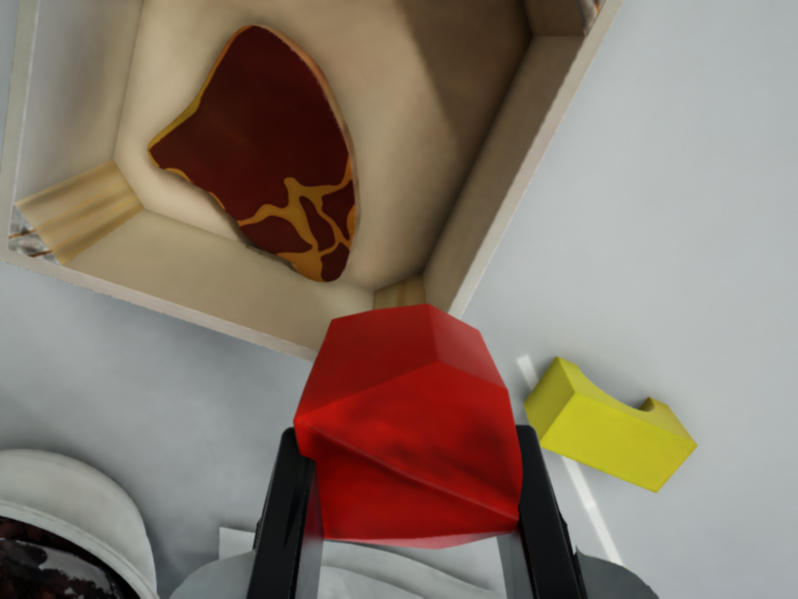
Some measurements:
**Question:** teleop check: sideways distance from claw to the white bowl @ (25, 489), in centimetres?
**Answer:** 15.5 to the left

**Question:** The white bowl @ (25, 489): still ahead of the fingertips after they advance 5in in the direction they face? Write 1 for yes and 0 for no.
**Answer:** 0

